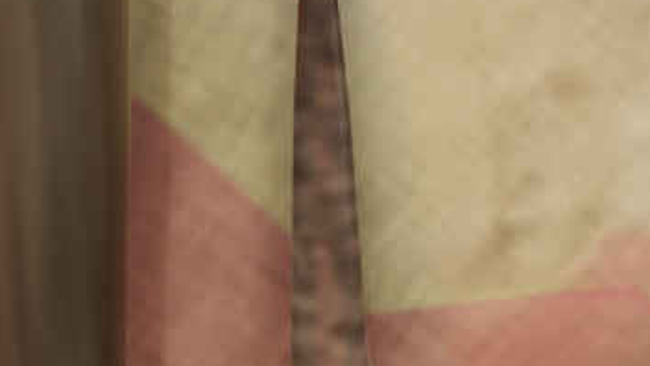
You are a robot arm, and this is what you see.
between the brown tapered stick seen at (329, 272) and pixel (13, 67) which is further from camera The brown tapered stick seen at (329, 272)
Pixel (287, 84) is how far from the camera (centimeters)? 12.8 centimeters
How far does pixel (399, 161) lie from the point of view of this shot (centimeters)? 13.2 centimeters
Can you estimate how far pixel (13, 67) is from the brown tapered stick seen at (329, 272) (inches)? 2.5 inches
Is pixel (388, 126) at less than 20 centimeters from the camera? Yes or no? Yes
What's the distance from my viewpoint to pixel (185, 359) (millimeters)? 142 millimeters
